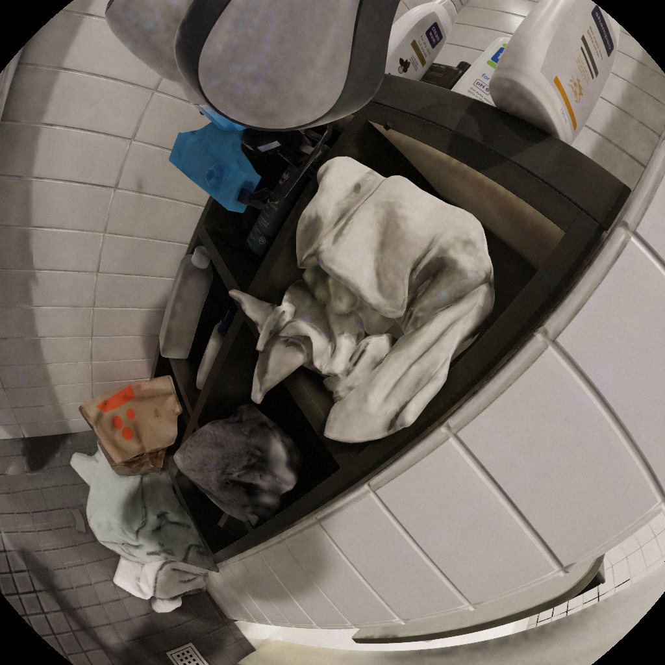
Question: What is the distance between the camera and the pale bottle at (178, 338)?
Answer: 458 mm, roughly.

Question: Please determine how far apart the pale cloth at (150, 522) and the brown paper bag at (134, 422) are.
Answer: My estimate is 229 mm.

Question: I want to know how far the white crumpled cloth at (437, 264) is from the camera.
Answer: That's 183 mm.

